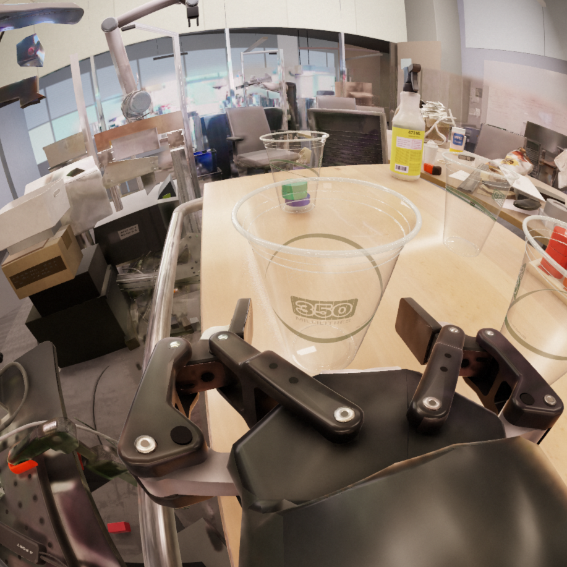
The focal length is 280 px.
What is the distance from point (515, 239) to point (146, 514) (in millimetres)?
516

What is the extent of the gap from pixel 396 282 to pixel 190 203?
0.426 meters

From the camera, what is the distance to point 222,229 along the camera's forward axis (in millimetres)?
361

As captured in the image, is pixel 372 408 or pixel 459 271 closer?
pixel 372 408

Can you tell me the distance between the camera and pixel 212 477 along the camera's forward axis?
0.056 metres

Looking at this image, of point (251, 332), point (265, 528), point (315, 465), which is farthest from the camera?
point (251, 332)

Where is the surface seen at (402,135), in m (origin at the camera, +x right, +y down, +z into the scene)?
(0.229, -0.285, 0.449)

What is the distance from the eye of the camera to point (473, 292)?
230 mm

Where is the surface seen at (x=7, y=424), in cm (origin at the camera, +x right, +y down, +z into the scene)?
(-34.6, 17.7, 19.0)

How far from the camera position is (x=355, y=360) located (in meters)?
0.185

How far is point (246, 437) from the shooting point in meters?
0.064

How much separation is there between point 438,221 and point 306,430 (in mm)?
383

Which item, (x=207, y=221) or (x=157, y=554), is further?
(x=207, y=221)

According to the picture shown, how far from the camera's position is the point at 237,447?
0.061 metres

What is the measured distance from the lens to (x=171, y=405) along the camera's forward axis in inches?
2.69

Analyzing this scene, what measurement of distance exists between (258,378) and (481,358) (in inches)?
3.93

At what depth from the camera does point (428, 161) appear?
1308 mm
